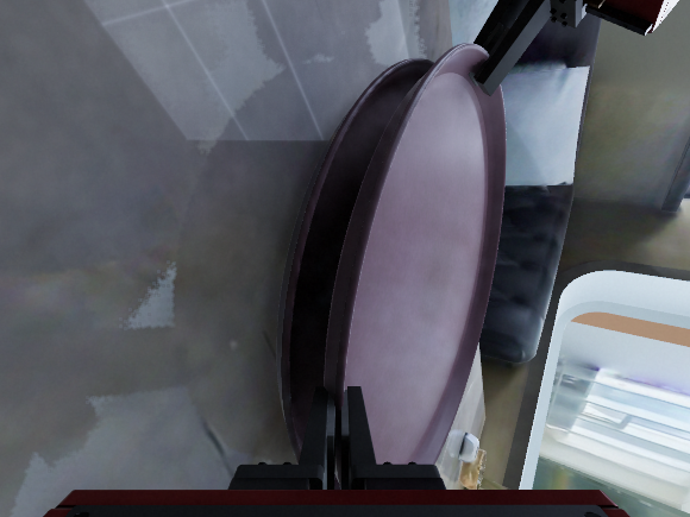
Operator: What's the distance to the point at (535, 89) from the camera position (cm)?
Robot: approximately 100.9 cm
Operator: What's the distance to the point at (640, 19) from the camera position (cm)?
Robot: approximately 24.2 cm
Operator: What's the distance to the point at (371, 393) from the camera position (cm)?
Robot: approximately 23.4 cm
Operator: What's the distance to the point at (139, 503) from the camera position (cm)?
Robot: approximately 9.8 cm
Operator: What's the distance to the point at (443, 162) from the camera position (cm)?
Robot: approximately 27.5 cm
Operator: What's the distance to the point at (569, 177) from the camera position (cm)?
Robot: approximately 118.7 cm
